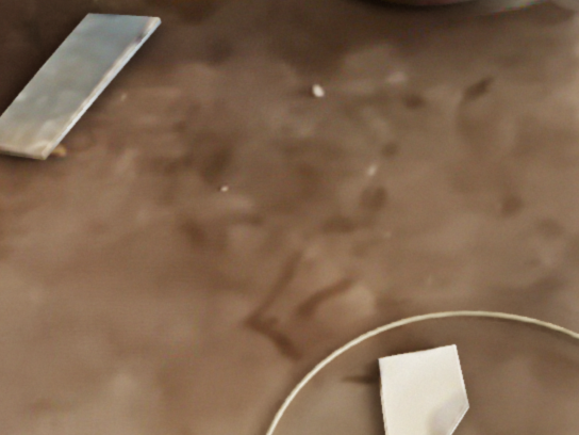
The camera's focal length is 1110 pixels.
What's the depth to the spot at (448, 388) (cm)? Number only.
31.9
Quick check: how far is the spot at (291, 393) from the pale grey rectangular slab @ (46, 97) (cm)? Number only.
16.2
How far off is the spot at (291, 393) from whoever took this picture (cm)? Number only.
32.7
Depth reading at the small cream scrap @ (433, 413) (cm)? Number only.
31.4
Relative to the camera, is the spot at (32, 143) nearer than the spot at (400, 380)? Answer yes or no.
No.
If you measured straight from the small cream scrap @ (433, 413) to the spot at (32, 143) with a ruler, what would you get (cm)? Number only.
18.2
